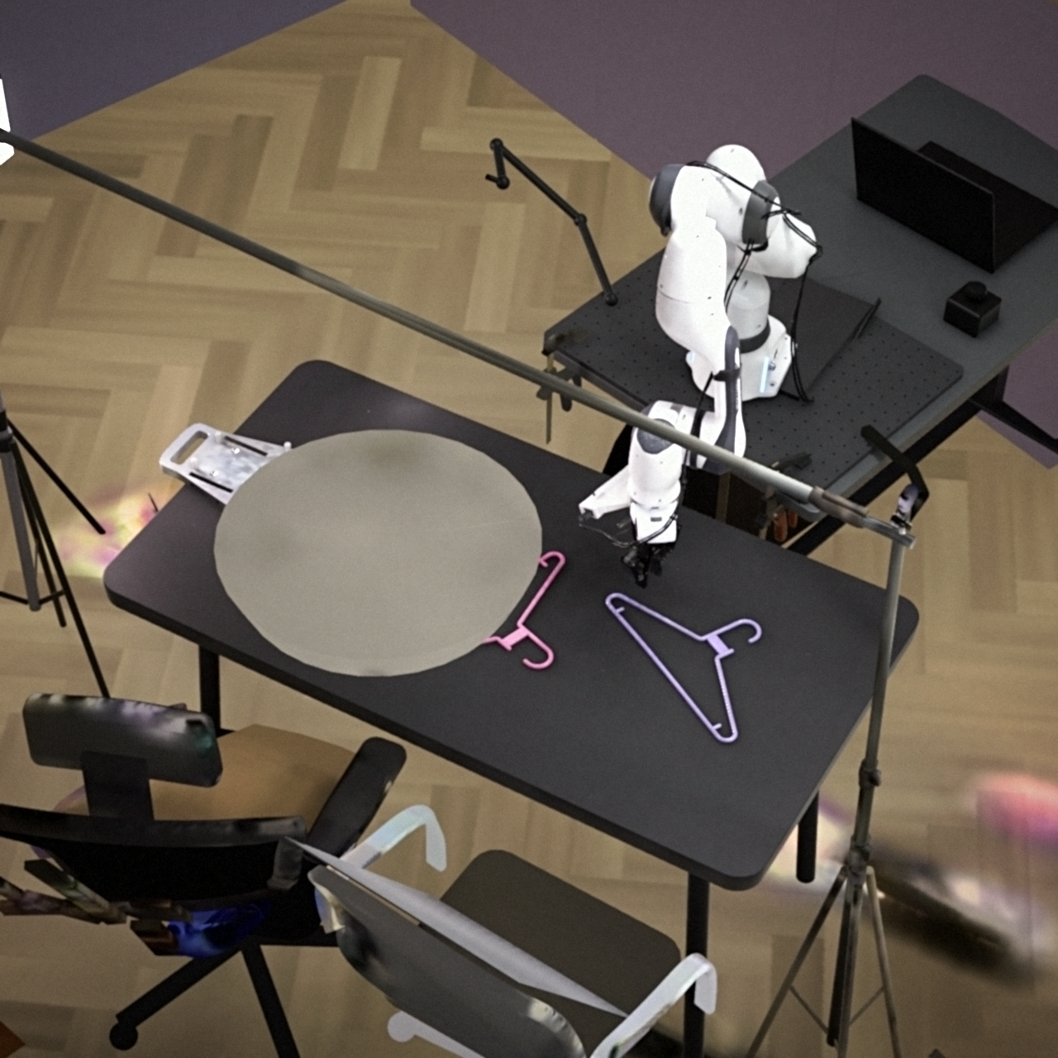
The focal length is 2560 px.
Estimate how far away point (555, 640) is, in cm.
445.8
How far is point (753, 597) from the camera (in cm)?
453.3
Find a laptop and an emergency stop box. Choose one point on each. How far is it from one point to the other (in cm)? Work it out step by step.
Laptop: pixel (929, 192), depth ≈ 498.7 cm
Emergency stop box: pixel (978, 308), depth ≈ 487.9 cm
Gap in the image plane ≈ 24.8 cm
Depth gap = 498.7 - 487.9 = 10.8 cm
Total distance = √(gap in the image plane² + depth gap²) = √(24.8² + 10.8²) = 27.0 cm
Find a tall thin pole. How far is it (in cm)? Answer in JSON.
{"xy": [844, 978], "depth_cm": 434.4}
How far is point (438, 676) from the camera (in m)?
4.398
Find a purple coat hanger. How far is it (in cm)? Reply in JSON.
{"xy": [710, 638], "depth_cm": 445.7}
